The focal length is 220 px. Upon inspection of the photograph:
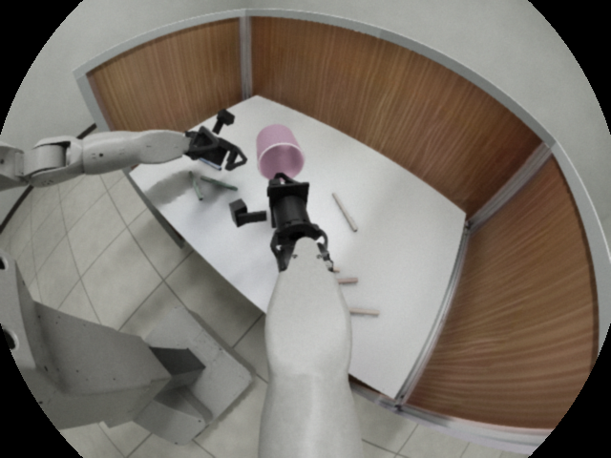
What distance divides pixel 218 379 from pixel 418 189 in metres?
1.12

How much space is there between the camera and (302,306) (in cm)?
22.1

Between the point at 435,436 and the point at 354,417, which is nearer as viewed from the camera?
the point at 354,417

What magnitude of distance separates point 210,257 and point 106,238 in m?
1.50

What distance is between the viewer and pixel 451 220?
66.5 cm

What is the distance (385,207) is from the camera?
656 mm

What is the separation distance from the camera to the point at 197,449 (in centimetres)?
66.2

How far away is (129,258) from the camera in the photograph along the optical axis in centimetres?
118.6

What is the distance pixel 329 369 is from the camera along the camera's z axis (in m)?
0.18

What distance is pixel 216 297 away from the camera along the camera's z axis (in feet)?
3.80

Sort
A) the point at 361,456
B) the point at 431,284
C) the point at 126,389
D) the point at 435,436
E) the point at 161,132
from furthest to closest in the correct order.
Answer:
1. the point at 435,436
2. the point at 431,284
3. the point at 161,132
4. the point at 126,389
5. the point at 361,456

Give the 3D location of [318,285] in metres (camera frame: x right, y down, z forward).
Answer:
(0.014, 0.064, 0.242)

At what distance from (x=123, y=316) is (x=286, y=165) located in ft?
4.65

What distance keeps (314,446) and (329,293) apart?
0.16 m

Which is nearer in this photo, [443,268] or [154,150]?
[154,150]

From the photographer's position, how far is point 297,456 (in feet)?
0.36

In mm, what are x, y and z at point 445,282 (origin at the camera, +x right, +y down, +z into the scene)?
(410, 158, 543)

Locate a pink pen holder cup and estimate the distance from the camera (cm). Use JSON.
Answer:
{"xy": [277, 154], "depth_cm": 48.4}
